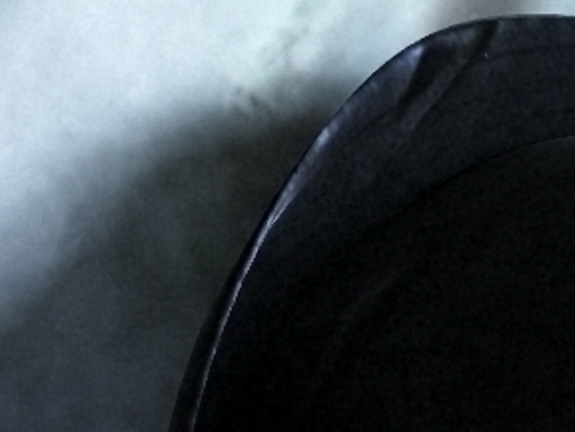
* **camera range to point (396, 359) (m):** 0.158
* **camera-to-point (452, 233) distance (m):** 0.172
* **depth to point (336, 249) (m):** 0.182
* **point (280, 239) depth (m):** 0.177
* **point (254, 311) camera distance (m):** 0.175
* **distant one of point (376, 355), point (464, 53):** point (464, 53)
